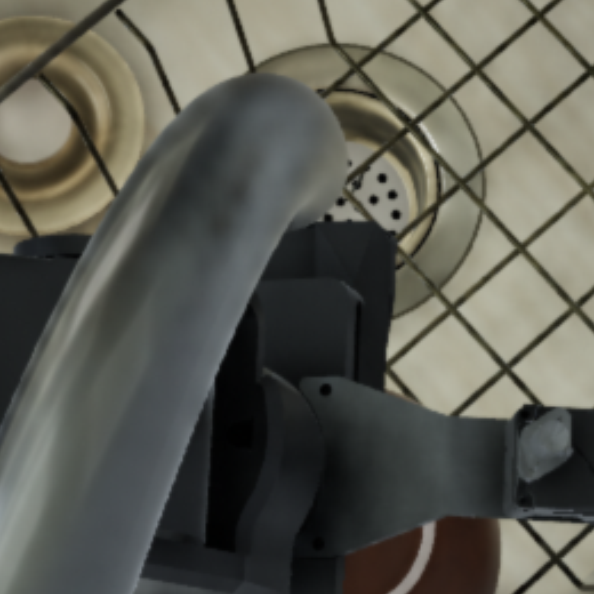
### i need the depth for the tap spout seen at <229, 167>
0.291 metres

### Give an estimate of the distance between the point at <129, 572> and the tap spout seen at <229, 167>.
0.060 metres

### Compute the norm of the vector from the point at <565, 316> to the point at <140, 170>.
0.425 metres

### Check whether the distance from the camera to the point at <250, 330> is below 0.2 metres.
no

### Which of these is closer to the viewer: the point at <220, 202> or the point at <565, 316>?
the point at <220, 202>

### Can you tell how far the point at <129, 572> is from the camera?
0.261 metres

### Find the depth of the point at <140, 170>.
0.292 metres

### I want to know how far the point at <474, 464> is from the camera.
0.534 metres

